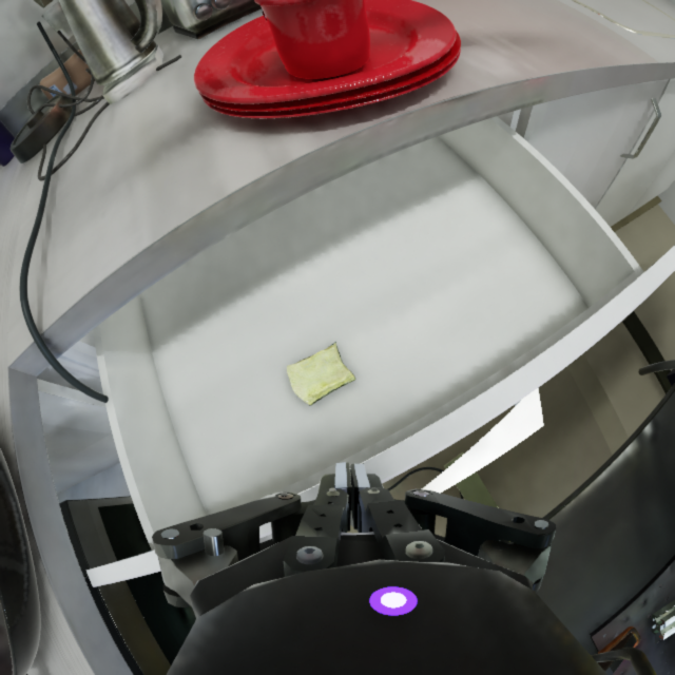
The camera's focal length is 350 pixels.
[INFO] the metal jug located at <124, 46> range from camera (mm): 309
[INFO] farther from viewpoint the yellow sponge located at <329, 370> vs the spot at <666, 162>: spot at <666, 162>
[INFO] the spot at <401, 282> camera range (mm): 407
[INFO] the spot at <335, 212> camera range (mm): 455
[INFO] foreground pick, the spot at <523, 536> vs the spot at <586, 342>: spot at <523, 536>
